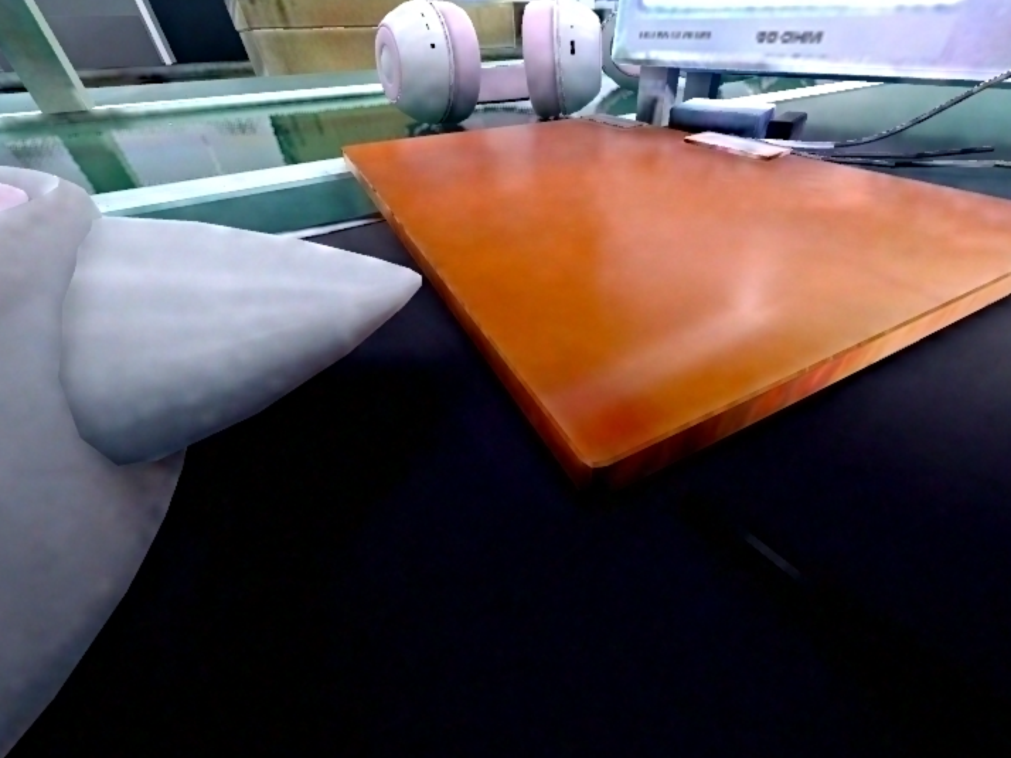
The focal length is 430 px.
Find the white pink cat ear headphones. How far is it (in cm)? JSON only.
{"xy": [431, 60], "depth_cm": 31.7}
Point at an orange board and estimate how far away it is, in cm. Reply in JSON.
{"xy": [763, 308], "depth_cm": 9.3}
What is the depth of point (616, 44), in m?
0.288
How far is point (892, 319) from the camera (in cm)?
8.8
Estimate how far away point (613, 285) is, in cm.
10.3
